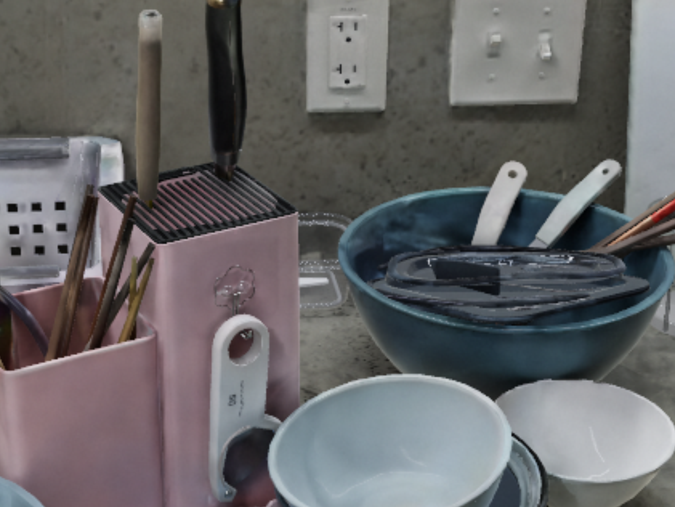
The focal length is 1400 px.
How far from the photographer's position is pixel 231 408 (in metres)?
0.864

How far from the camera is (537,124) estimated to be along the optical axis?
4.224 ft

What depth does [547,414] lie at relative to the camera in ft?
3.301

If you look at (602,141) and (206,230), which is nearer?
(206,230)

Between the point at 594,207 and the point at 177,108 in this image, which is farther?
the point at 177,108

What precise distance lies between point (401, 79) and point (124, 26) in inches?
9.82

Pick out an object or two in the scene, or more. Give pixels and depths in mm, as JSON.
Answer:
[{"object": "small light blue bowl", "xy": [436, 451], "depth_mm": 916}, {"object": "chopstick", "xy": [103, 315], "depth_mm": 823}, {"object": "white peeler", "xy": [234, 421], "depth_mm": 870}]

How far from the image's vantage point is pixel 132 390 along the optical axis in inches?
33.02

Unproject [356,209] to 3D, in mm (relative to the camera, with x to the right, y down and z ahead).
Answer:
(18, -41, 1307)

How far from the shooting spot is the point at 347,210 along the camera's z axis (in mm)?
1307

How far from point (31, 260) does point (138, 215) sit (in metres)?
0.455

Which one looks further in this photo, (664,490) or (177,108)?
(177,108)

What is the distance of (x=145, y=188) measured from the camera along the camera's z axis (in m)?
0.848

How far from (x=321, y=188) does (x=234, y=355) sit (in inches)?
17.52

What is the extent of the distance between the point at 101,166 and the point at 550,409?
1.438 feet

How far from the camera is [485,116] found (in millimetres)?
1279

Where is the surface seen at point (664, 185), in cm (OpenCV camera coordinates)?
(29.1, -6.1, 125.7)

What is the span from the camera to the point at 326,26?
122.2 cm
